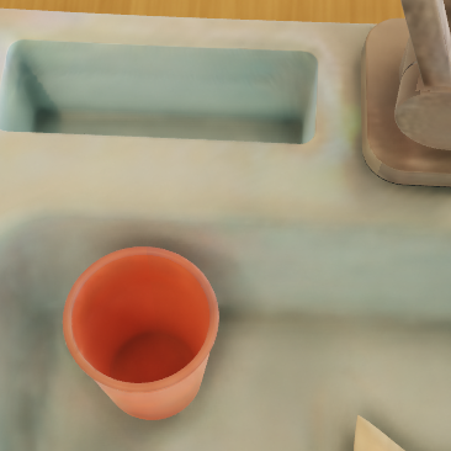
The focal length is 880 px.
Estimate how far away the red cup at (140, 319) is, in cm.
25.7
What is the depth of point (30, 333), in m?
0.284
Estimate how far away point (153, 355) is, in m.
0.287
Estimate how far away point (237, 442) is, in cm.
27.8
